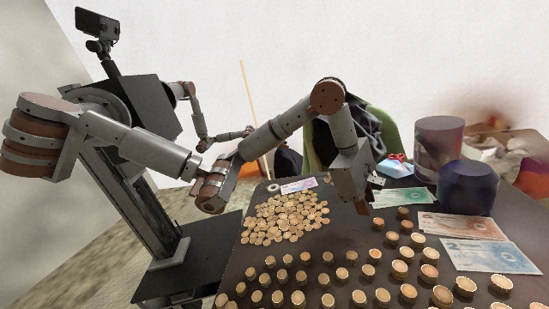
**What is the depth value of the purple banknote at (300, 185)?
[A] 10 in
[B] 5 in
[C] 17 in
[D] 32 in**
[D]

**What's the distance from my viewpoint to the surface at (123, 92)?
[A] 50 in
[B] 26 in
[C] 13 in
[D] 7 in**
[B]

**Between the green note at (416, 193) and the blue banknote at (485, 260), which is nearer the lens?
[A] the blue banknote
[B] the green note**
[A]

